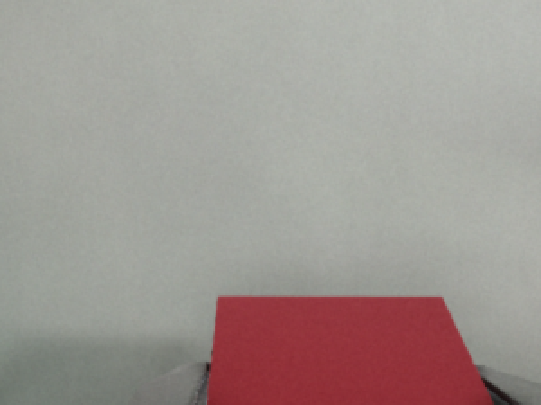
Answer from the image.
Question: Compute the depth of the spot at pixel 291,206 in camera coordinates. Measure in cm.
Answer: Depth: 15.9 centimetres.

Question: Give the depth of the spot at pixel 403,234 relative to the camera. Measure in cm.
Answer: Close to 15.8 centimetres.

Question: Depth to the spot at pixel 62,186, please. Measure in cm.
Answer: The spot at pixel 62,186 sits about 15.9 centimetres away.

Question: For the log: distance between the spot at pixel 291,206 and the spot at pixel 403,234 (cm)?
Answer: About 2.3 centimetres.

